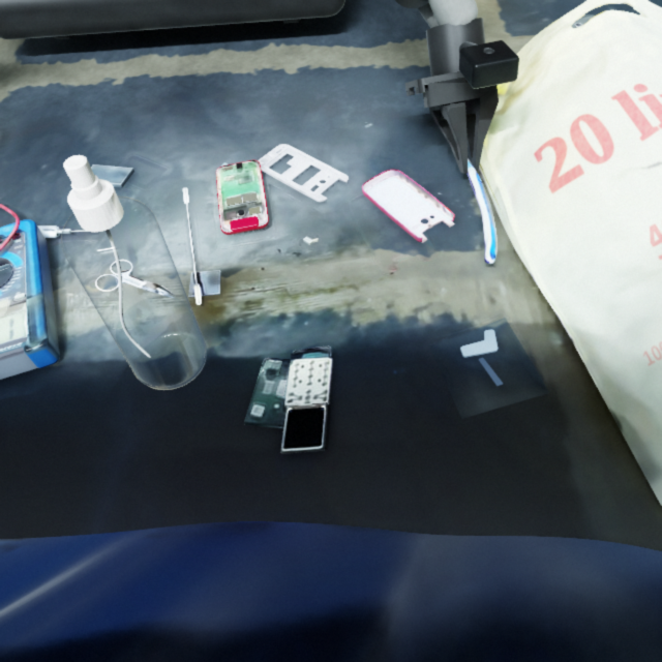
The scene depth at the red phone housing located at column 248, row 216 is six hundred sixty-nine millimetres.
Relative to the camera, the phone keypad board located at column 306, row 384 sits at a depth of five hundred forty-seven millimetres.
The z-distance from the camera to the point at column 368, row 63 is eight hundred thirty-nine millimetres.
Out of the clear plastic spray bottle located at column 123, row 284 and the point at column 654, row 92, closest to the camera is the clear plastic spray bottle located at column 123, row 284.
Measured from the camera, the small clear plastic bag located at column 475, row 374 is five hundred thirty-four millimetres away.
